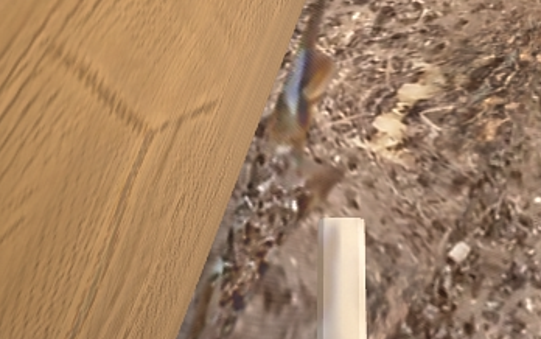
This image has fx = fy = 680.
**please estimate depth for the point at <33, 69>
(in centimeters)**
28.7 cm

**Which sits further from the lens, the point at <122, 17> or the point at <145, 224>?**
The point at <145, 224>

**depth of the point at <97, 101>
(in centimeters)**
34.2 cm

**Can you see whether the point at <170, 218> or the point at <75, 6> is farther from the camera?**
The point at <170, 218>

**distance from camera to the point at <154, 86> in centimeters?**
39.7 cm

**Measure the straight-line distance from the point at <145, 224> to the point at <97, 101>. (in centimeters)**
12.0 cm

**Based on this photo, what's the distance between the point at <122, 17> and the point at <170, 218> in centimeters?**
17.5 cm

